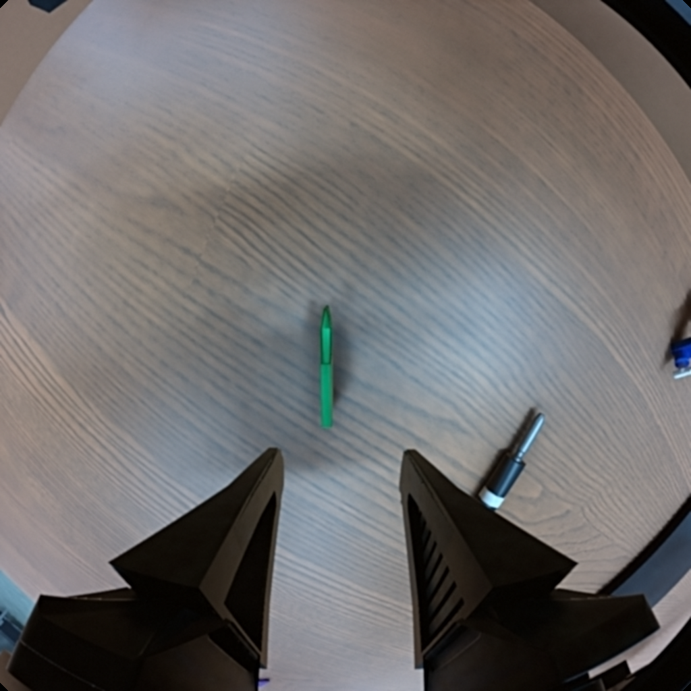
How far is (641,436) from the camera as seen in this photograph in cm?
16.2

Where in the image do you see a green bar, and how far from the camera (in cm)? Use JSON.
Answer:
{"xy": [328, 384], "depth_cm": 12.7}

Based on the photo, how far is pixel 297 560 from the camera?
16.9cm

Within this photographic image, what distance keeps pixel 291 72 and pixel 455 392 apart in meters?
0.175

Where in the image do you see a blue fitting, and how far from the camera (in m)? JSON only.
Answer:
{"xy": [683, 362], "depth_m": 0.136}

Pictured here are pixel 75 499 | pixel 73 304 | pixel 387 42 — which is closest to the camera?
pixel 387 42

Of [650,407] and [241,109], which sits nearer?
[241,109]

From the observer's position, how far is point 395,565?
0.172m

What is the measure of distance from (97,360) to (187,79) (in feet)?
0.513

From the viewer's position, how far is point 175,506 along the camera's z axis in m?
0.162

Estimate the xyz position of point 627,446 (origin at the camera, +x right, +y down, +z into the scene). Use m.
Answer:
(0.193, 0.069, 0.163)

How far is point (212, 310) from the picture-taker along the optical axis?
14.2 centimetres

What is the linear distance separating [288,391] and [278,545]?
0.098 metres

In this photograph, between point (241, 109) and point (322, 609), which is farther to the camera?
point (322, 609)

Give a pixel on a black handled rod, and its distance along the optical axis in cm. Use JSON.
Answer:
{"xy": [491, 494], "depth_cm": 15.0}

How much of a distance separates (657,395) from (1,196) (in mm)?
474

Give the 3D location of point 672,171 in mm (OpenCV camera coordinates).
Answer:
(229, -122, 128)

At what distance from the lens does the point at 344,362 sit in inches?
5.82

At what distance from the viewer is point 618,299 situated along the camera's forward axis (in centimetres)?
14.5

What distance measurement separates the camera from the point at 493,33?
11.5 centimetres
